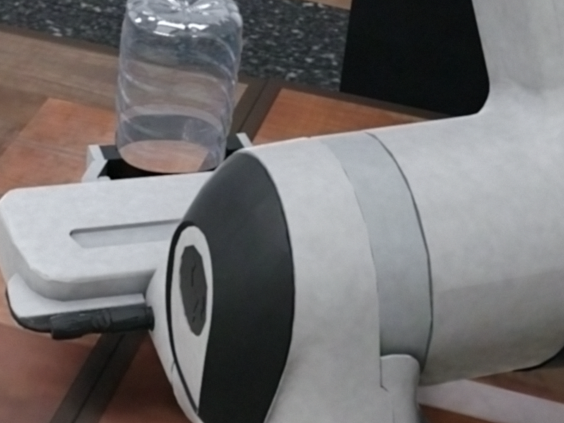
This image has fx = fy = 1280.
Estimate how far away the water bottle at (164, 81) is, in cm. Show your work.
Physical size ≈ 5.9 cm
Opposite edges: (117, 78), (236, 88)
Size in the image = sqrt((236 - 117)^2 + (88 - 78)^2) = 119 px
Distance = focal length * physical size / size in the image = 1280 * 5.9 / 119 = 63.5 cm
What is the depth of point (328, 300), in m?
0.413
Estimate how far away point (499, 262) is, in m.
0.428
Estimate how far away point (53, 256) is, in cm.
56.8
